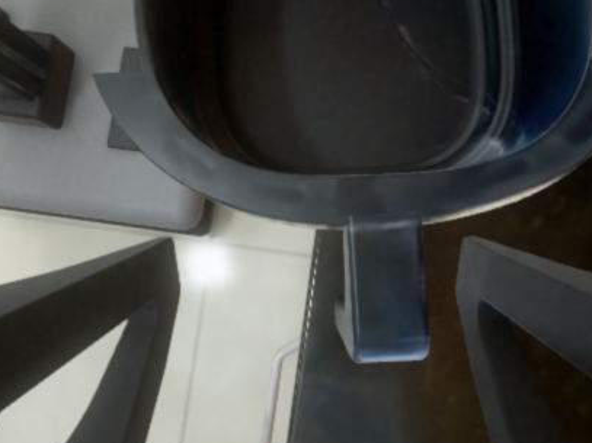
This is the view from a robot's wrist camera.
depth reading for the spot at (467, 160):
26.2 centimeters
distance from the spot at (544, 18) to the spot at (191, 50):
16.9 centimeters
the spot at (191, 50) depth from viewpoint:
26.3 centimeters
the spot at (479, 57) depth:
28.2 centimeters
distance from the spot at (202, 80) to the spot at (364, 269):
14.5 centimeters
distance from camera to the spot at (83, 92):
102.0 centimeters
